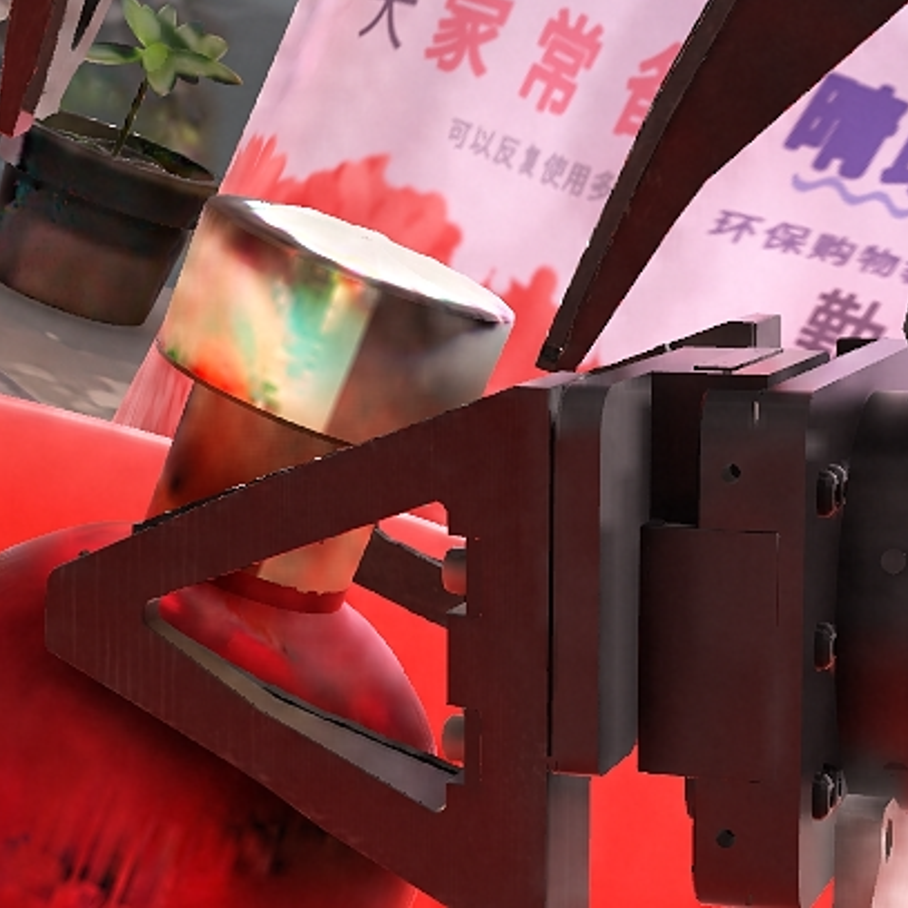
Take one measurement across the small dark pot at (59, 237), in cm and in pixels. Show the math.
Actual span ~ 16.2 cm
Opposite edges: (32, 298), (188, 22)
Span in pixels = sqrt((188 - 32)**2 + (298 - 22)**2) = 317 px
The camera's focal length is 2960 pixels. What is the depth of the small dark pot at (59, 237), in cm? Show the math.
Depth = focal length * actual span / span in pixels = 2960 * 16.2 / 317 = 151.3 cm
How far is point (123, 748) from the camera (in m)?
0.392
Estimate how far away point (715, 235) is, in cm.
64.6
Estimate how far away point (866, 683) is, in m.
0.378
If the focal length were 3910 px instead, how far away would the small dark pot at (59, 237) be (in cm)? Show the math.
Depth = focal length * actual span / span in pixels = 3910 * 16.2 / 317 = 199.8 cm
